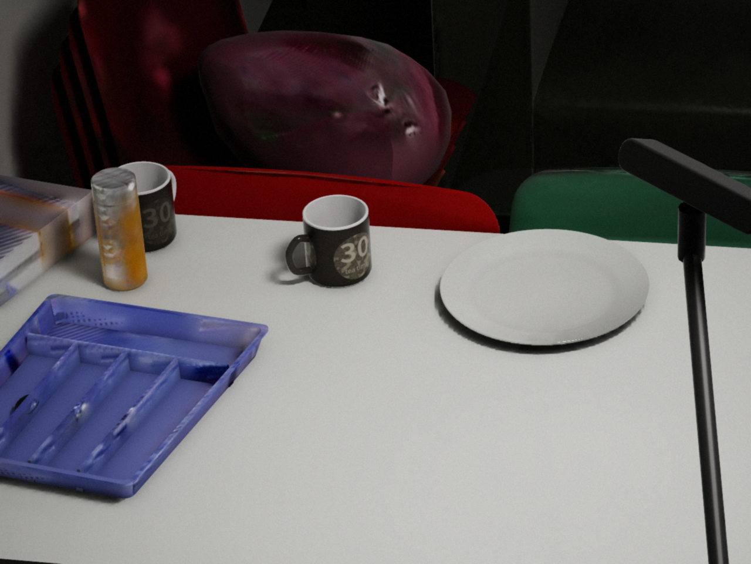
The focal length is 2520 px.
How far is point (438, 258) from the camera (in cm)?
328.4
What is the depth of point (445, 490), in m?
2.87
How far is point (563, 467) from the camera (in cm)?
289.3
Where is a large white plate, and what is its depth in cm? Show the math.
Location: (548, 268)
Endpoints: (440, 287), (649, 287)
Span in pixels = 649 − 440 = 209 px
Physical span ≈ 26.3 cm
Depth = focal length × physical span ÷ span in pixels = 2520 × 26.3 ÷ 209 = 317.1 cm
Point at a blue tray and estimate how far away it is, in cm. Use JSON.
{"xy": [146, 377], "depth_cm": 308.6}
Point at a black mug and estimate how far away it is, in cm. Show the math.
Location: (333, 228)
Endpoints: (328, 195), (328, 286)
Span in pixels = 286 − 195 = 91 px
Physical span ≈ 11.9 cm
Depth = focal length × physical span ÷ span in pixels = 2520 × 11.9 ÷ 91 = 329.5 cm
